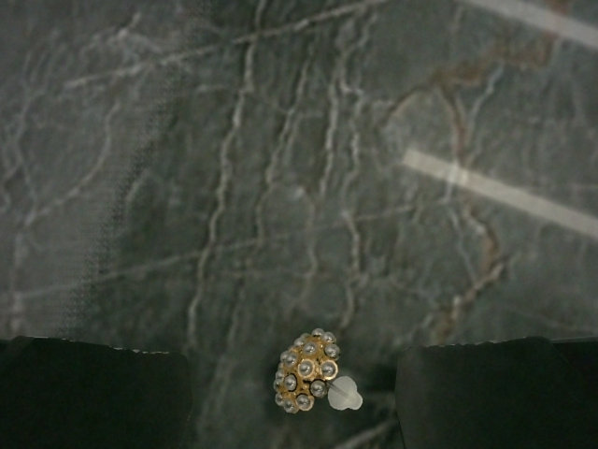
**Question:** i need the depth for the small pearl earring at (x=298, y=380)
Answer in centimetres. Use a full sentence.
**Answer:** Along the camera's viewing axis, the small pearl earring at (x=298, y=380) is 7.6 centimetres out.

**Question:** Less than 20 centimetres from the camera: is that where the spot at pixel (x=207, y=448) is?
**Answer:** yes

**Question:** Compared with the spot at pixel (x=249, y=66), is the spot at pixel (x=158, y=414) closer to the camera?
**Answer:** yes

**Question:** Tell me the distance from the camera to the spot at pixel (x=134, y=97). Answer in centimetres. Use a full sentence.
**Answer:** The photo places the spot at pixel (x=134, y=97) at a depth of 9.1 centimetres.

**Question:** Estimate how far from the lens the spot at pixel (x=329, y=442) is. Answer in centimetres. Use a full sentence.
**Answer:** The z-distance from the camera to the spot at pixel (x=329, y=442) is 8.7 centimetres.

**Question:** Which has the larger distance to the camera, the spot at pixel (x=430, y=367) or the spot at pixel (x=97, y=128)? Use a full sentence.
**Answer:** Of the pair the spot at pixel (x=430, y=367) and the spot at pixel (x=97, y=128), the one farther out is the spot at pixel (x=97, y=128).

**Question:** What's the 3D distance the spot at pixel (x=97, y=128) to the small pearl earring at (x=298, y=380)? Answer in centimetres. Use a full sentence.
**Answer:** A string stretched from the spot at pixel (x=97, y=128) to the small pearl earring at (x=298, y=380) would measure 6.0 centimetres.

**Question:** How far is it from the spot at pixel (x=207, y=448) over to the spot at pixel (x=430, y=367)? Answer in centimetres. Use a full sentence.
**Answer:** A straight line from the spot at pixel (x=207, y=448) to the spot at pixel (x=430, y=367) would be 4.9 centimetres long.

